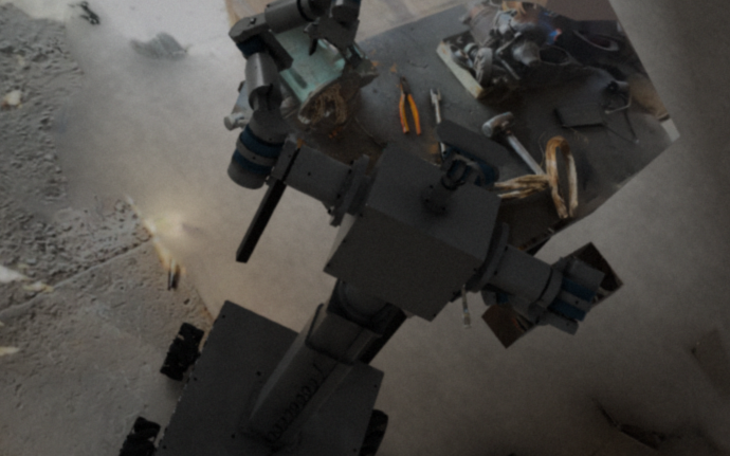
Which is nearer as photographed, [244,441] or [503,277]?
[503,277]

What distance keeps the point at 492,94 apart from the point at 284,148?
118.9cm

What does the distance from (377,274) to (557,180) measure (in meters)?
1.030

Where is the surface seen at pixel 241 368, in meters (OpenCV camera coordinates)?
(-0.370, 0.422, 3.139)

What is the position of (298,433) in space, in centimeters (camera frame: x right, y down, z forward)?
(-19.5, 60.5, 308.1)

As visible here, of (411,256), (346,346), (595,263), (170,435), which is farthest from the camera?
(595,263)

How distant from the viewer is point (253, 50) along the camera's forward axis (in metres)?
2.383

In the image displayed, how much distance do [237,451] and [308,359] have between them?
20.29 inches

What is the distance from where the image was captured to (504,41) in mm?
3187

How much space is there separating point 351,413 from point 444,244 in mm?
1216

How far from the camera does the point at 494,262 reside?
217.2cm

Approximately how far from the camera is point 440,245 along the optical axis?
6.964ft

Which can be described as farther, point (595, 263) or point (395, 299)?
point (595, 263)

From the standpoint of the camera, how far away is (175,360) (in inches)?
128.32

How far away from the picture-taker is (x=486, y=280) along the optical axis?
218.7 cm

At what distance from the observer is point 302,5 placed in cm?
224.4

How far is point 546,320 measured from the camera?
2254mm
